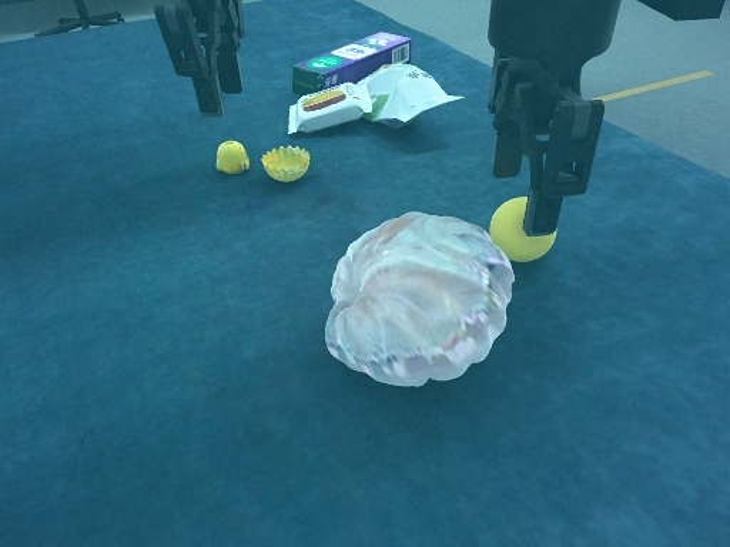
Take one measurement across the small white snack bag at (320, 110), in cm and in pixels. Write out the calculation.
Real span ≈ 9.8 cm
Opposite edges: (289, 119), (369, 96)
Apparent span = √((369 - 289)² + (119 - 96)²) = 83 px
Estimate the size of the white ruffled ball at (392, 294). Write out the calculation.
Real span ≈ 10.4 cm
Opposite edges: (332, 284), (505, 315)
Apparent span = √((505 - 332)² + (315 - 284)²) = 176 px
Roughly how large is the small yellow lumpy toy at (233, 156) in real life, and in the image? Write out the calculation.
Real span ≈ 3.2 cm
Opposite edges: (233, 141), (233, 173)
Apparent span = 173 - 141 = 32 px
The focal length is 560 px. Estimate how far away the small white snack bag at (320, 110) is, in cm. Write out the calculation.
Depth = focal length · real span / apparent span = 560 · 9.8 / 83 = 66.1 cm
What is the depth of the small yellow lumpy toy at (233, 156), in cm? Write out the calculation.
Depth = focal length · real span / apparent span = 560 · 3.2 / 32 = 56.0 cm
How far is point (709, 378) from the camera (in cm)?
35.1
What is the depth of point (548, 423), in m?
0.33
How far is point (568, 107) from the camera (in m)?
0.31
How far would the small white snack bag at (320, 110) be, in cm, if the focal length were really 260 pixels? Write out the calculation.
Depth = focal length · real span / apparent span = 260 · 9.8 / 83 = 30.7 cm
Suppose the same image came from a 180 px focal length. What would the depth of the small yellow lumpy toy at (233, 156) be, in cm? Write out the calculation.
Depth = focal length · real span / apparent span = 180 · 3.2 / 32 = 18.0 cm
